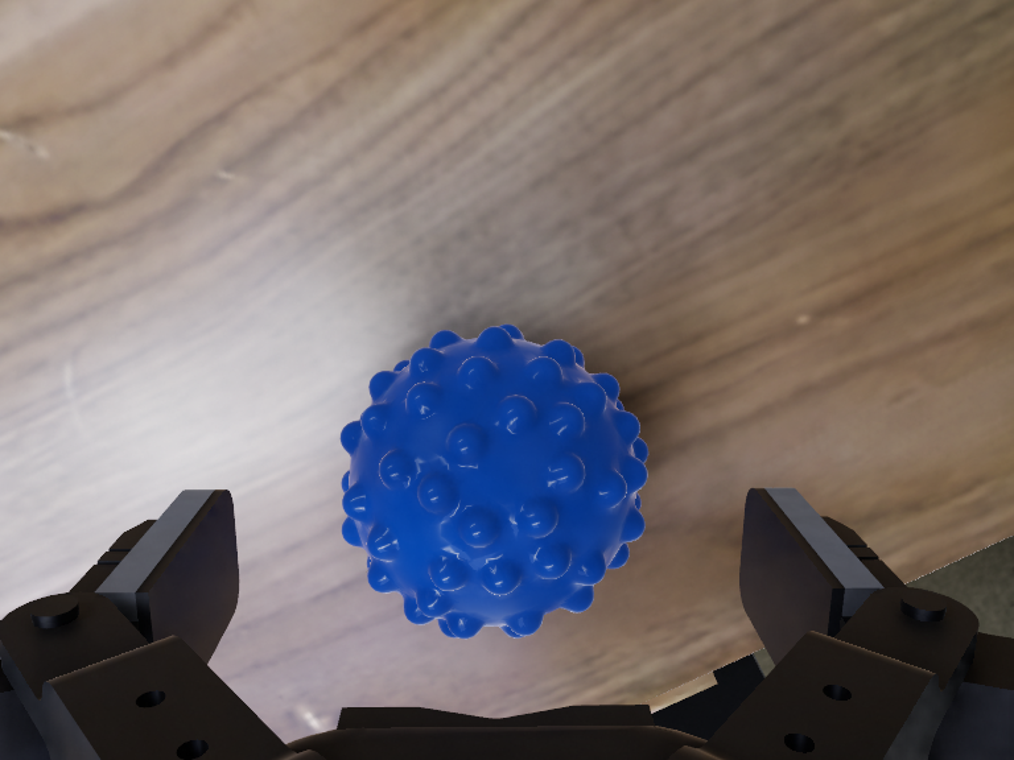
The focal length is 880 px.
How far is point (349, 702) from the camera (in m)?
0.23
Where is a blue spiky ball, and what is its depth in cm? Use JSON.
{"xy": [474, 525], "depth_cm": 14.8}
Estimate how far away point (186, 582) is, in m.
0.12
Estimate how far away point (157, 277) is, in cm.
19.7
